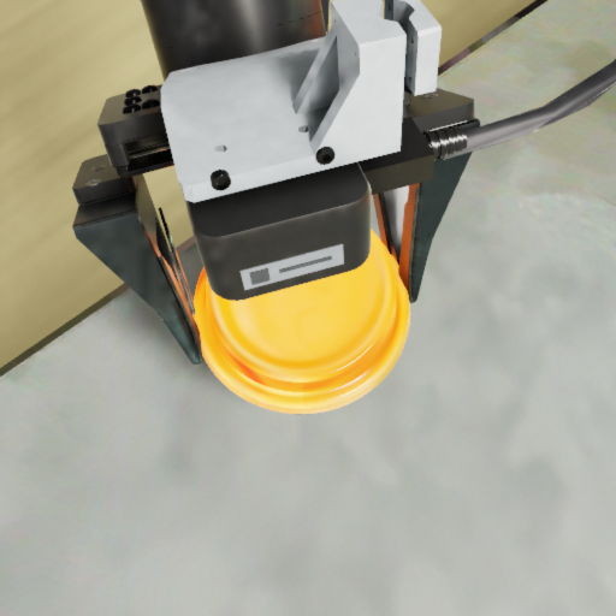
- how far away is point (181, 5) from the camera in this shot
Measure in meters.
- 0.189 m
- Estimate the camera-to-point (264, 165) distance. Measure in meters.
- 0.144 m
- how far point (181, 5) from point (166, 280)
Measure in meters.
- 0.087 m
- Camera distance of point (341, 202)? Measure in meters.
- 0.145 m
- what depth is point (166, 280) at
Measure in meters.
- 0.223 m
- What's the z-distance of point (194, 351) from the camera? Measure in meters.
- 0.253 m
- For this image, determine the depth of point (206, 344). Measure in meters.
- 0.256 m
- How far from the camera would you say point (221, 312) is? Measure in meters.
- 0.247 m
